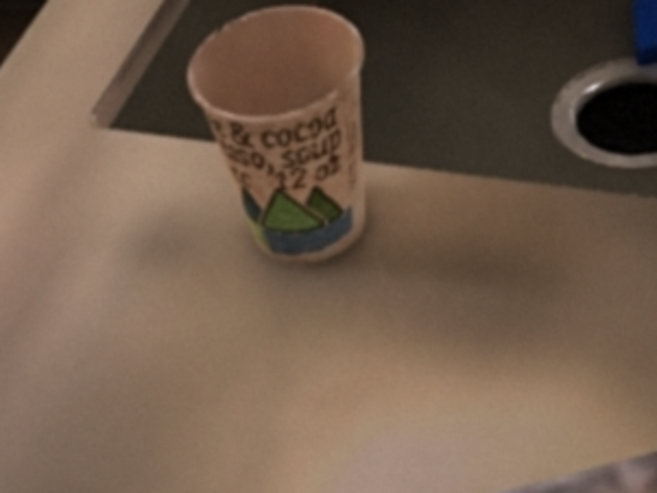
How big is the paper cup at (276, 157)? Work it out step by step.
Real size ≈ 13.1 cm
Opposite edges: (276, 7), (276, 259)
Apparent size = 259 − 7 = 252 px
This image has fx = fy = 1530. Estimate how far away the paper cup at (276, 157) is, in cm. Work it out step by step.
Depth = focal length × real size ÷ apparent size = 1530 × 13.1 ÷ 252 = 79.5 cm
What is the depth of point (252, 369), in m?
0.783
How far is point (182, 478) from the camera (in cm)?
74.6
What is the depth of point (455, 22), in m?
1.203
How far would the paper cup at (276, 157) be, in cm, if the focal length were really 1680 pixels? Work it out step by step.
Depth = focal length × real size ÷ apparent size = 1680 × 13.1 ÷ 252 = 87.3 cm
